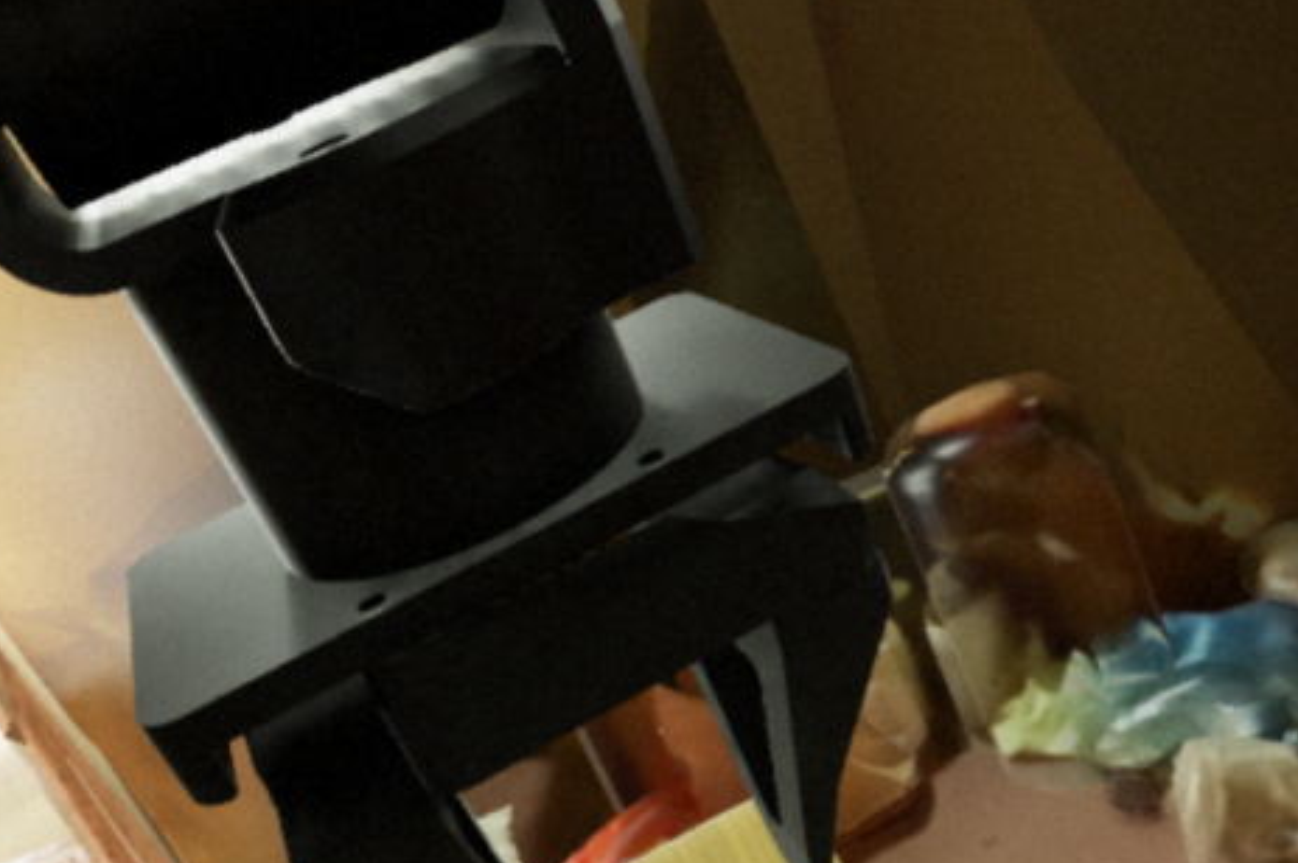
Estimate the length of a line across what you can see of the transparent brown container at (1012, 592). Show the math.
Physical size ≈ 26.1 cm
Endpoints: (942, 618), (1138, 547)
Size in the image = √((1138 - 942)² + (618 - 547)²) = 208 px
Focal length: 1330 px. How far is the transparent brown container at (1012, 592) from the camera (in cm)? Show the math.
Depth = focal length × physical size / size in the image = 1330 × 26.1 / 208 = 166.9 cm
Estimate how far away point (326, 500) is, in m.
0.17
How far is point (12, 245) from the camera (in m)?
0.14
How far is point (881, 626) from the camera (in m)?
0.19
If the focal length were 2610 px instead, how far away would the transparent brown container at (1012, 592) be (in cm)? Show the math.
Depth = focal length × physical size / size in the image = 2610 × 26.1 / 208 = 327.5 cm
